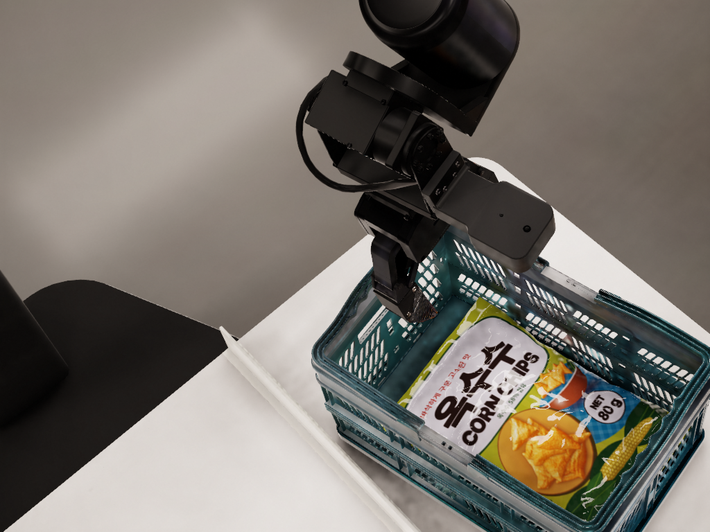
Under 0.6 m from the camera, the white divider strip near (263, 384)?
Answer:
no
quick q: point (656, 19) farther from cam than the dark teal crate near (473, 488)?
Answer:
yes
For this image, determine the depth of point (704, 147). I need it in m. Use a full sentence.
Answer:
The estimated depth of point (704, 147) from the camera is 2.3 m.
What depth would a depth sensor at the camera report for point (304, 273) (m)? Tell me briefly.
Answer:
The camera's distance to point (304, 273) comes out to 2.3 m.
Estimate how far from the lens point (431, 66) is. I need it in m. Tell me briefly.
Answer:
In camera coordinates, point (431, 66) has a depth of 0.9 m.
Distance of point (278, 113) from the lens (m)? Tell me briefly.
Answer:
From the lens, point (278, 113) is about 2.5 m away.
